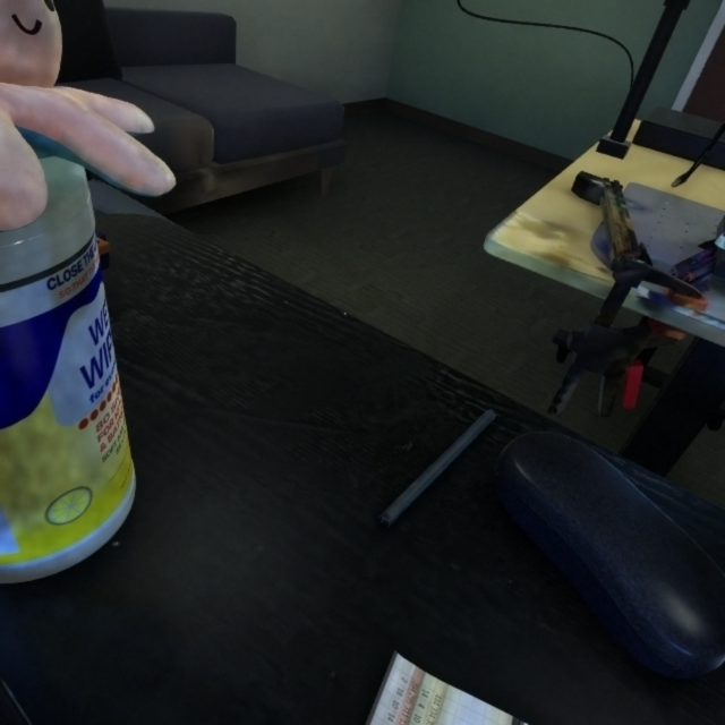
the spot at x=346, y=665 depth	282 millimetres
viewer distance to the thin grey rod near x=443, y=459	398 millimetres
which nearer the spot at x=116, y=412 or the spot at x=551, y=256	the spot at x=116, y=412
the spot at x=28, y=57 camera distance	186 millimetres
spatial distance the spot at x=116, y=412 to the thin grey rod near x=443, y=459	229 millimetres
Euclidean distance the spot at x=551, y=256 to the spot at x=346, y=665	554 millimetres
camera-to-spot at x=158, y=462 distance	365 millimetres
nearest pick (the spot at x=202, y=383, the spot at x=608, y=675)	the spot at x=608, y=675
